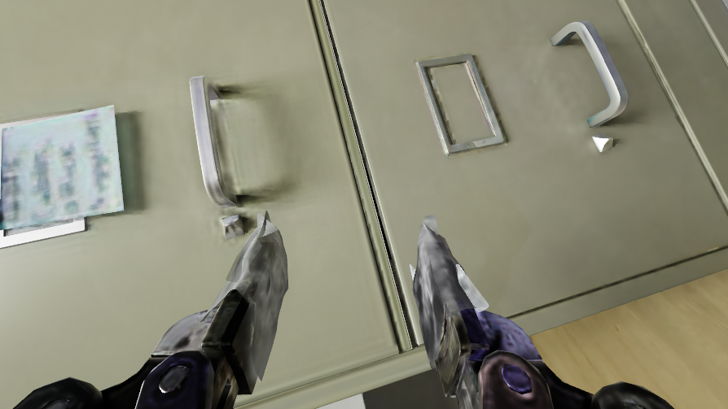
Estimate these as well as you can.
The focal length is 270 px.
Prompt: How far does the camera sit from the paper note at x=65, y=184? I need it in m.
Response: 0.169

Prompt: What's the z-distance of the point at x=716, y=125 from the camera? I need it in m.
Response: 0.266

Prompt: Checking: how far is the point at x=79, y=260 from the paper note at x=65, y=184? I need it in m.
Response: 0.052

